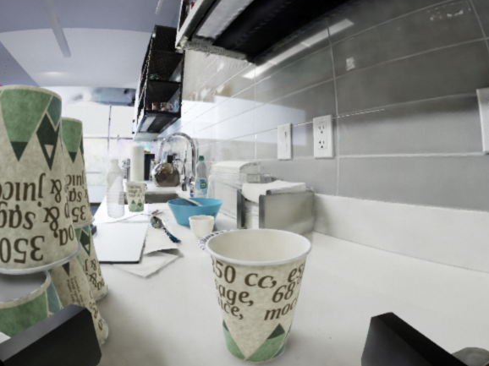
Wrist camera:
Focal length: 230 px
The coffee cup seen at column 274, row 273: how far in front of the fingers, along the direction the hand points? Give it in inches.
3.4 in.
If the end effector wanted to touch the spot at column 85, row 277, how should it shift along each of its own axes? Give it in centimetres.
Left 14.9 cm, then down 3.9 cm, then forward 11.5 cm.
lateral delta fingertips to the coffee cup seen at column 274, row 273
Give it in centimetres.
Right 2.7 cm.
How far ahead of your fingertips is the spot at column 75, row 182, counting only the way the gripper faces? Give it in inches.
5.1 in.
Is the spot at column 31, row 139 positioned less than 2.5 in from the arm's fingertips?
Nope.
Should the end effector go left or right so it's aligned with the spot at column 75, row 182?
Left.
